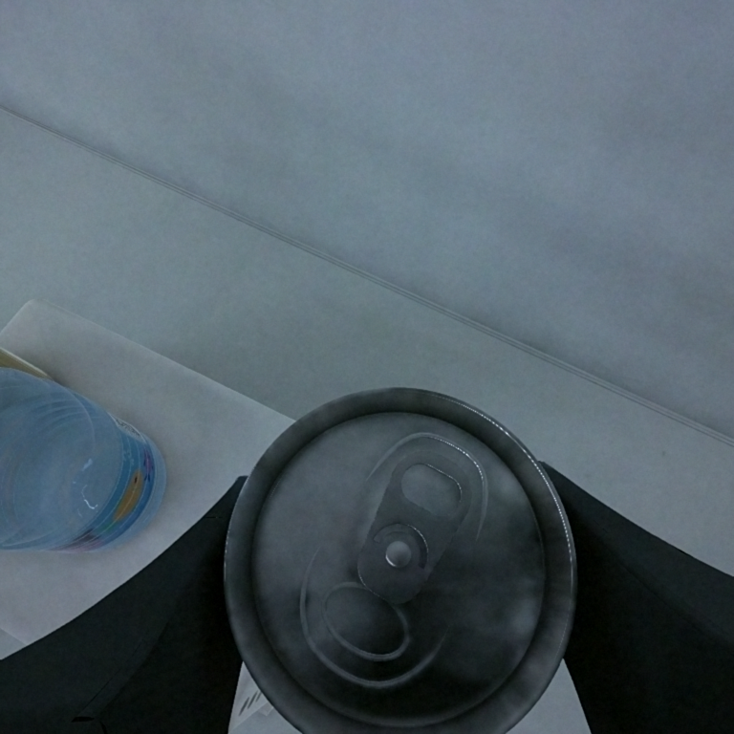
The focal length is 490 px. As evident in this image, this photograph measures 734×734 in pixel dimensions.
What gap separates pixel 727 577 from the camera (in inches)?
2.66

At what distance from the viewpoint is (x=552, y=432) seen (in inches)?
16.67

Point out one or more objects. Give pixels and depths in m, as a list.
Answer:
- soda can [412, 515]: 0.080 m

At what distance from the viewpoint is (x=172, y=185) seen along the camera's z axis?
1.712 feet

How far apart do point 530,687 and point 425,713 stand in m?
0.02

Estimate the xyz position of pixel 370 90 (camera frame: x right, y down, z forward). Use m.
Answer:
(0.002, -0.165, 0.294)

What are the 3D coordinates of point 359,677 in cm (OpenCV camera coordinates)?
(-0.1, 4.7, 7.4)

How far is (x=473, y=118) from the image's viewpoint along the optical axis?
0.906 ft

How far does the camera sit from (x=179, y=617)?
0.07 meters

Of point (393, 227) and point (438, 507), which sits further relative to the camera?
point (393, 227)

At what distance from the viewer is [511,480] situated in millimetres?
84

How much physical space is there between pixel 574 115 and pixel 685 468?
1.028 feet

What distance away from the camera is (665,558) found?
0.07 m

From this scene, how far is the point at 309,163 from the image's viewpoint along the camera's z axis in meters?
0.38

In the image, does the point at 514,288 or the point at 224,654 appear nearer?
the point at 224,654

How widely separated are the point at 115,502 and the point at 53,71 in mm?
437

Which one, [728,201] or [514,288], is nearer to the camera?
[728,201]

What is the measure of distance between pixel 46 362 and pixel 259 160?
22.9cm
